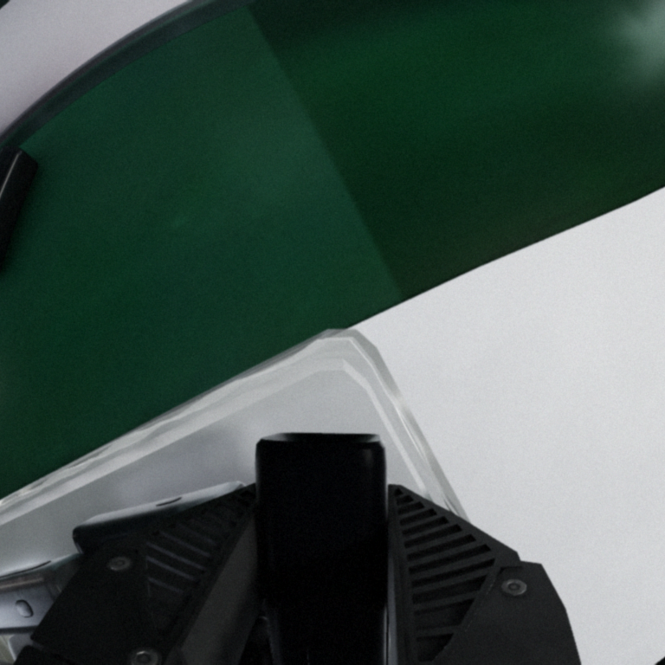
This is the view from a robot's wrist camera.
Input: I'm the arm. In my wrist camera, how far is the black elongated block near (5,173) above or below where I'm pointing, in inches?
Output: 6.6 in up
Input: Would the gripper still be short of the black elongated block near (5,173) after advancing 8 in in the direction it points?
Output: no
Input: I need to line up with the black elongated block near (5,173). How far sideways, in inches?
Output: 10.0 in left
